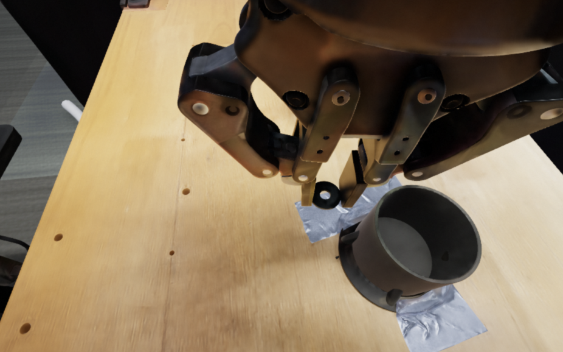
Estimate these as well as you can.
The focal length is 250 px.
### Okay, the black taped holder seen at (377,262) versus the washer seen at (318,189): which one's closer to the camera?
That's the washer.

### Looking at this photo, would you say pixel (227,96) is nearer to the camera than pixel (197,344)? Answer yes or no.
yes

### What is the depth value of pixel (337,45), in m?
Somewhere near 0.068 m.

